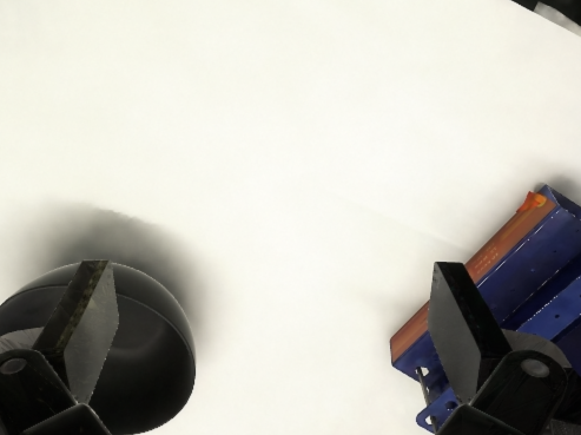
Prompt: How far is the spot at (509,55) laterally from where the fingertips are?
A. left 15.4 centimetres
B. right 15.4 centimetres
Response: B

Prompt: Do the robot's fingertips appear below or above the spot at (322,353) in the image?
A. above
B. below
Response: A

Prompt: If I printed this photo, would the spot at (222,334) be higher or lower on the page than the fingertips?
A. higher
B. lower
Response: B

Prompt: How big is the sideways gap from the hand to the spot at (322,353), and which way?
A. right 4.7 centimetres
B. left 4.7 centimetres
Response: A

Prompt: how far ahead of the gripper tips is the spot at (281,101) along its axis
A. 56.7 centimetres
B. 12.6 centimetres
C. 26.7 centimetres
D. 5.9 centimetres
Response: C

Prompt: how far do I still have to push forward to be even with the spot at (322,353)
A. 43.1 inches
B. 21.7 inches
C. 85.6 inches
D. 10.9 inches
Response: D

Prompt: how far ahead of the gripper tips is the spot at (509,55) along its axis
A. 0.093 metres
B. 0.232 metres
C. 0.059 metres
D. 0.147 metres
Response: B

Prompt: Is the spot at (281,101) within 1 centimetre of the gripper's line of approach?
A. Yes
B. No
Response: B

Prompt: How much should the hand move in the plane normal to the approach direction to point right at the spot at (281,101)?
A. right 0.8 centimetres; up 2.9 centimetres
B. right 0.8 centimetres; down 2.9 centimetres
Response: B

